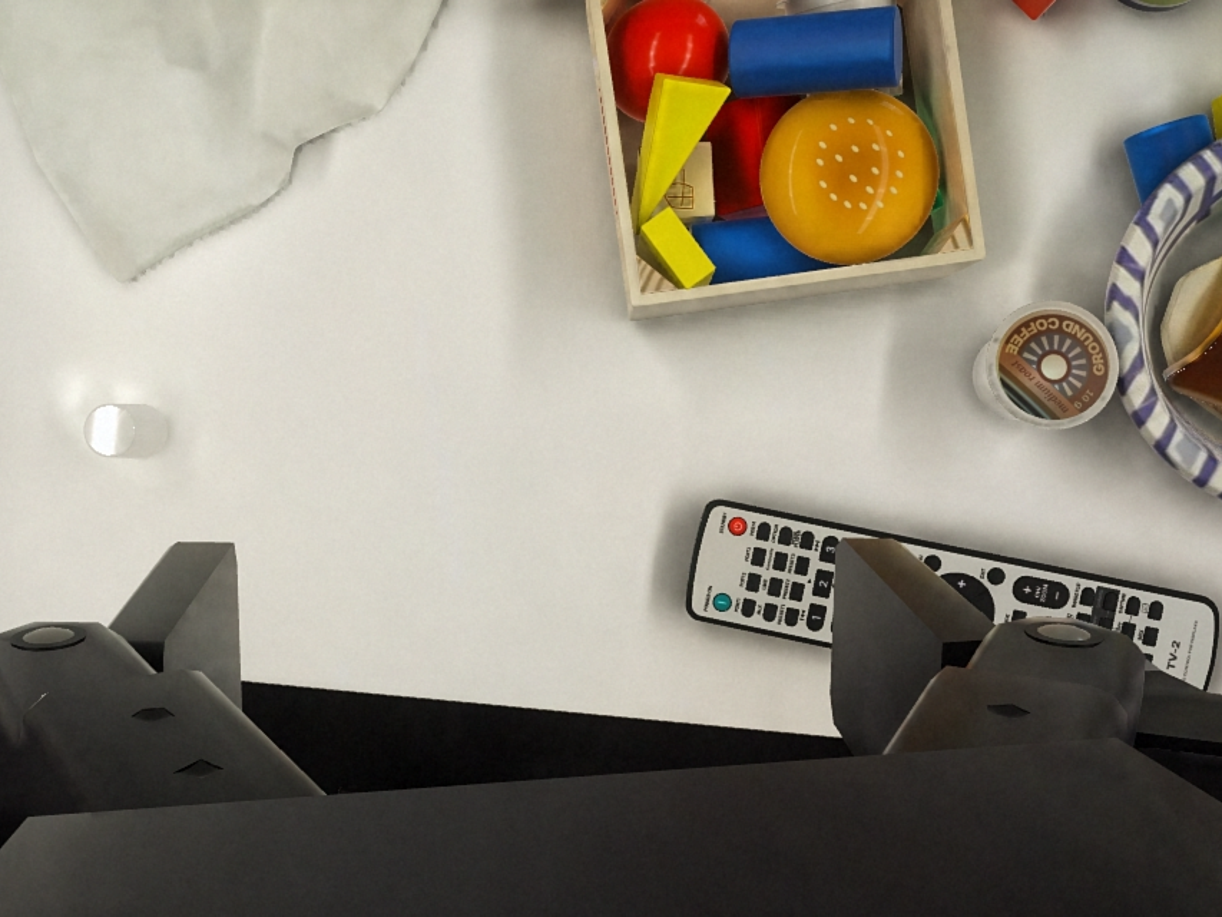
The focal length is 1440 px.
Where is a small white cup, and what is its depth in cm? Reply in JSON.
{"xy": [1063, 341], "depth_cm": 53.9}
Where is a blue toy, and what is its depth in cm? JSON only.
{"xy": [772, 43], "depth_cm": 53.2}
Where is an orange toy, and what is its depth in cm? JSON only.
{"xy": [838, 182], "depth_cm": 53.7}
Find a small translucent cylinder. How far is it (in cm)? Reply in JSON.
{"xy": [122, 434], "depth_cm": 57.7}
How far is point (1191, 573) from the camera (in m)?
0.58
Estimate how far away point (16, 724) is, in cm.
9.6
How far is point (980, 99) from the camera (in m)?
0.59
